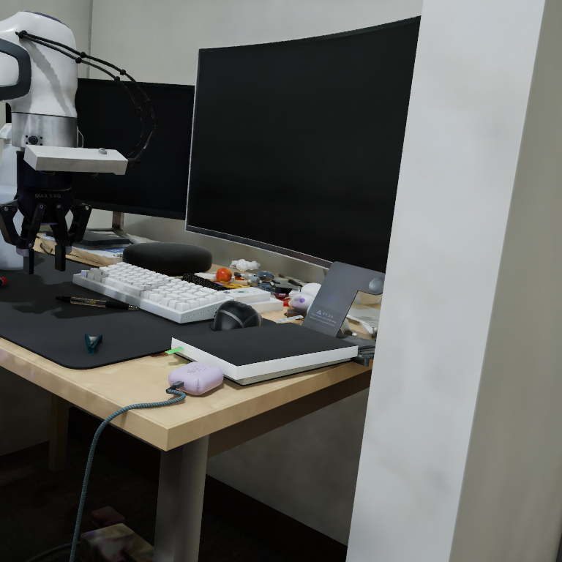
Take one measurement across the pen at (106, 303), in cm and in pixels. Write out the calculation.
True size: about 14.2 cm
Endpoints: (55, 297), (138, 308)
Size in the image = sqrt((138 - 55)^2 + (308 - 297)^2) = 84 px
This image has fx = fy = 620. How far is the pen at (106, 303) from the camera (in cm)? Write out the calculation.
Depth = focal length * true size / size in the image = 620 * 14.2 / 84 = 104.8 cm
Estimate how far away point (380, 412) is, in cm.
67.3
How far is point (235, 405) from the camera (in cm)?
69.0
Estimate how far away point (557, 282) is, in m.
0.787
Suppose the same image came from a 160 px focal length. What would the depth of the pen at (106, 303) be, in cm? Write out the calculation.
Depth = focal length * true size / size in the image = 160 * 14.2 / 84 = 27.0 cm
